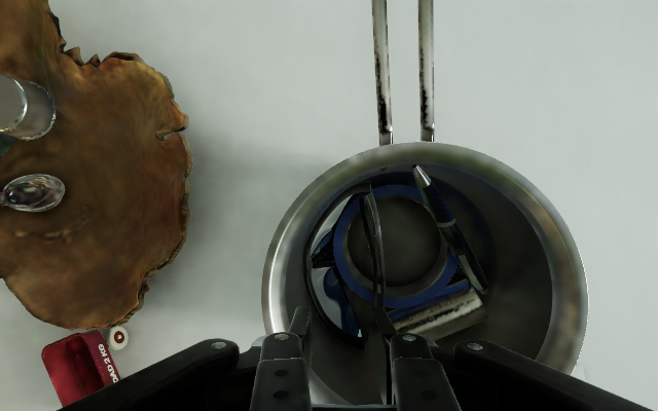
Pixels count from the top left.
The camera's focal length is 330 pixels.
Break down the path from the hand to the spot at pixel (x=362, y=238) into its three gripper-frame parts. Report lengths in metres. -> right: 0.023 m, up: 0.027 m and forward: 0.130 m
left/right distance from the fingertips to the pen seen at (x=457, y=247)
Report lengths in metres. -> right: 0.082 m
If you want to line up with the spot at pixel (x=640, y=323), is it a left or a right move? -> right
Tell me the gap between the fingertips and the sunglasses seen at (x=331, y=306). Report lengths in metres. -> 0.121 m
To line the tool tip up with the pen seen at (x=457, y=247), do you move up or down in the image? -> up
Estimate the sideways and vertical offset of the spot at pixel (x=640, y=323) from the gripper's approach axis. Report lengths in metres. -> right: 0.245 m and down: 0.040 m
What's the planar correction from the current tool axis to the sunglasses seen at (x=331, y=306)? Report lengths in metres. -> left: 0.003 m and down: 0.027 m
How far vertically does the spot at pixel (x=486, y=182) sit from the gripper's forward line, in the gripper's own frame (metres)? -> up: 0.068 m
